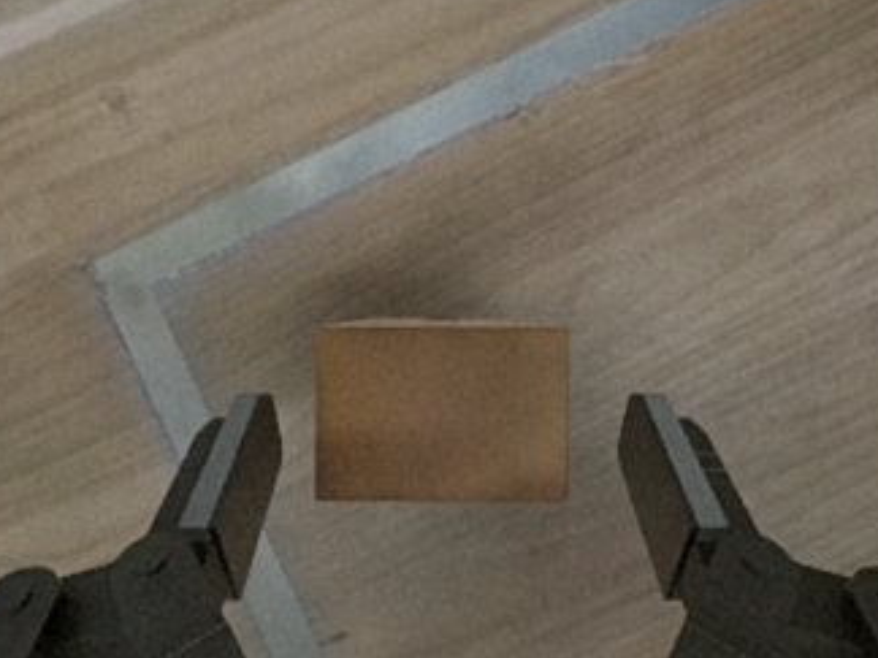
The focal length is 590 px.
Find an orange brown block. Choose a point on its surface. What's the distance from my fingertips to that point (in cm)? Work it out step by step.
Where the fingertips would meet: at (450, 410), depth ≈ 14.1 cm
Orange brown block: at (418, 421), depth ≈ 12.5 cm
Ahead = object depth - fingertip depth = 12.5 - 14.1 = -1.6 cm
Right of the fingertips ≈ -0.7 cm
Down from the fingertips ≈ 0.0 cm
Straight-line distance = √(ahead² + right² + down²) = √((-1.6)² + (-0.7)² + 0.0²) = 1.7 cm
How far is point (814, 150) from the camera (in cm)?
22.6
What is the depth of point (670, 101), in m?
0.226
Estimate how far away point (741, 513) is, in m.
0.108
